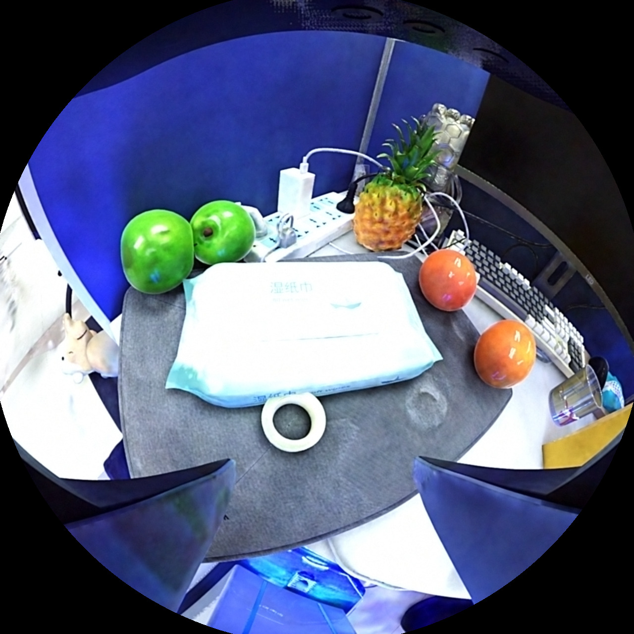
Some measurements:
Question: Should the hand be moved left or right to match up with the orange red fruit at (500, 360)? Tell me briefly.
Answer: Right, no doubt.

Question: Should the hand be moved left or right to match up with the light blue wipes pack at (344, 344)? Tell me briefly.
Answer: Right, no doubt.

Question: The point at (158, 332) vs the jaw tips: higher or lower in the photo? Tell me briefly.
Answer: The point at (158, 332) is higher in the photo.

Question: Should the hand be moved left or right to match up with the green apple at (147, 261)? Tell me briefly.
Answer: Left, no doubt.

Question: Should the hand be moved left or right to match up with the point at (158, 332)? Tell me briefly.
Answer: Left, no doubt.

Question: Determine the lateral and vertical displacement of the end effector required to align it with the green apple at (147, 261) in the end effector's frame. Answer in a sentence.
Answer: Move 141 mm left and 111 mm up.

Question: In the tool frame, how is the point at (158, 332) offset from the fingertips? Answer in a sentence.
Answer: It's 148 mm left, 56 mm up and 98 mm forward.

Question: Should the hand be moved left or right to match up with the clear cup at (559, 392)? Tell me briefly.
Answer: Right, no doubt.

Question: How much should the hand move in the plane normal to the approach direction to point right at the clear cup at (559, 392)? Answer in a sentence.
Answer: Move 397 mm right and 50 mm down.

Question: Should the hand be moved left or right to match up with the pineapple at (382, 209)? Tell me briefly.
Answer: Right, no doubt.

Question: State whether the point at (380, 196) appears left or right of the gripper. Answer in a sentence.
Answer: I'd say right.

